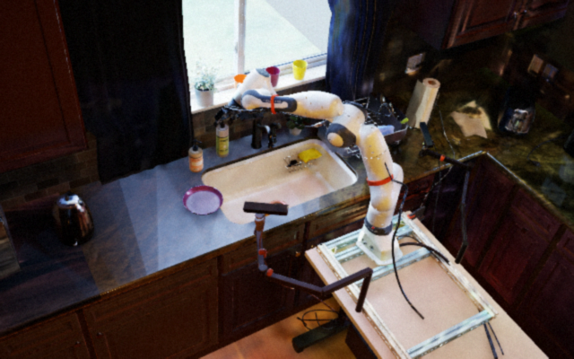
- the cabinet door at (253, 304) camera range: 2.90 meters.
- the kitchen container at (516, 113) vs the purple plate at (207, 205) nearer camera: The purple plate.
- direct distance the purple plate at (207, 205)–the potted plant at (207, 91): 0.53 meters.
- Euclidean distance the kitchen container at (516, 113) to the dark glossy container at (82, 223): 2.30 meters.
